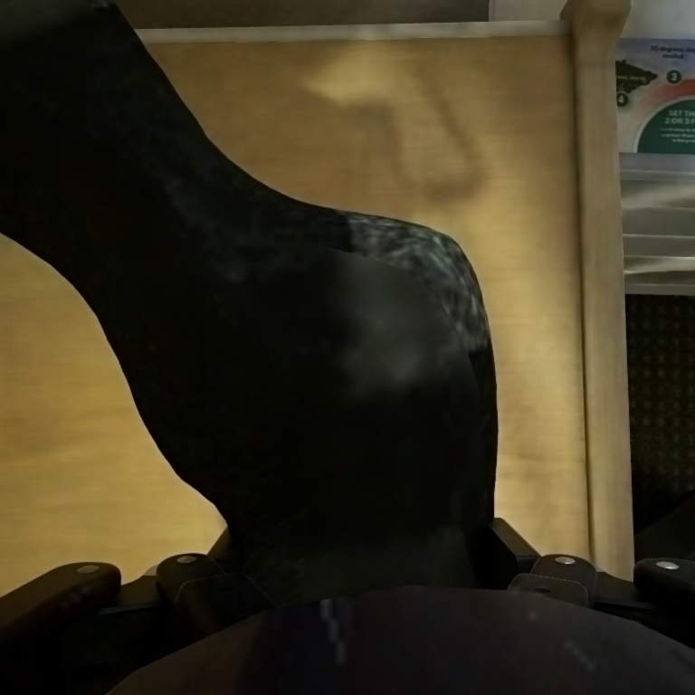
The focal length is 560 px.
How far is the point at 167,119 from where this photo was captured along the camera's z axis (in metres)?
0.132

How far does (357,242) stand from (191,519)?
0.179 meters

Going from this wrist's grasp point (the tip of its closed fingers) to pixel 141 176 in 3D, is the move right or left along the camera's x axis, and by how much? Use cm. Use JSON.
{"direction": "left", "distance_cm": 5.0}

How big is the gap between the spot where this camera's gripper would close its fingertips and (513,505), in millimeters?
120

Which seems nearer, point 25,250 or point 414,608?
point 414,608

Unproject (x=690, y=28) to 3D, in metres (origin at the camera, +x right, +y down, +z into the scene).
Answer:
(0.224, -0.208, 0.363)

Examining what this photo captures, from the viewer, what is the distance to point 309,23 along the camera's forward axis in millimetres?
422

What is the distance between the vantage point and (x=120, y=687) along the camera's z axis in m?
0.035

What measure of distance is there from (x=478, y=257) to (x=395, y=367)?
145 millimetres

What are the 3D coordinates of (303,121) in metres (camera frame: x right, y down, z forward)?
(-0.022, -0.111, 0.273)

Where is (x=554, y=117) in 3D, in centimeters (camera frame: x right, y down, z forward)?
(10.0, -11.2, 27.0)

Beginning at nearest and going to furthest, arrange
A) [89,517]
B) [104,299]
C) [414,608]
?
[414,608] → [104,299] → [89,517]

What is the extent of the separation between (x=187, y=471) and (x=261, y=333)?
4.0 cm

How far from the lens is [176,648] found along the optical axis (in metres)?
0.092

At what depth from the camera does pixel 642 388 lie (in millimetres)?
956

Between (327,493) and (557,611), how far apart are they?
4.17 inches

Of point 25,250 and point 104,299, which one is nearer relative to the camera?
point 104,299

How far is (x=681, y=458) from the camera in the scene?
947mm

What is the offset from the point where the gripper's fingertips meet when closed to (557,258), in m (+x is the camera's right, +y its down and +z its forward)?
(0.095, -0.102, 0.102)

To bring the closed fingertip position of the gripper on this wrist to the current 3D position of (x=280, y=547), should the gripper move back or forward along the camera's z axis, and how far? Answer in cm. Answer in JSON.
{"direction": "back", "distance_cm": 2.7}

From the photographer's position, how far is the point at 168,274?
121 mm

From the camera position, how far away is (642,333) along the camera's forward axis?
0.962 m

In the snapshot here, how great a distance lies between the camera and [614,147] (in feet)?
0.870

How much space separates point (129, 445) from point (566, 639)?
264 mm

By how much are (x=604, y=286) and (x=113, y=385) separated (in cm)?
23.8

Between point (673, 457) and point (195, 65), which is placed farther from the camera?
point (673, 457)

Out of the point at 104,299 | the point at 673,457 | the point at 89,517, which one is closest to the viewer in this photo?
the point at 104,299
